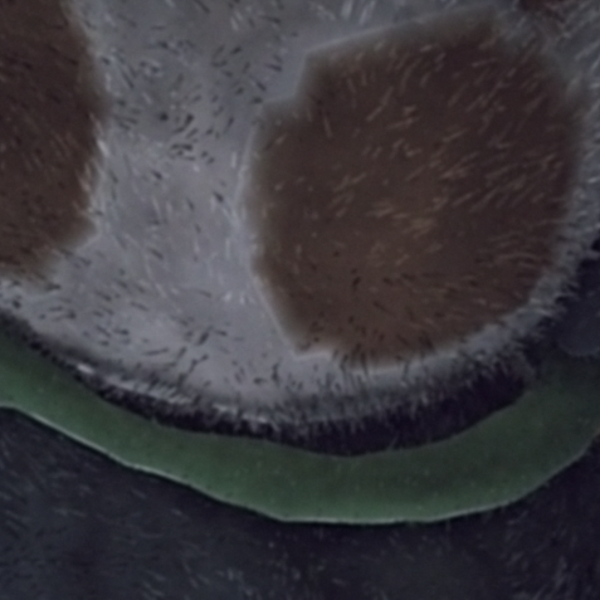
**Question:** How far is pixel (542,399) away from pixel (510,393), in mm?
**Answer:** Straight line: 13 millimeters.

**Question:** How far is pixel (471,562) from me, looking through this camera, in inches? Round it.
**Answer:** I'd say 2 inches.

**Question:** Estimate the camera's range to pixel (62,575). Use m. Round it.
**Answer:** About 0.06 meters.

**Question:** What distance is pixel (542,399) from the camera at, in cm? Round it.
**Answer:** Looks like 6 centimeters.

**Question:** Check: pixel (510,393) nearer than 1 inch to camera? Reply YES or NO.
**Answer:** NO.

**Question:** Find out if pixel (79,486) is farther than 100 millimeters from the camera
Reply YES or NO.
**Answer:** NO.

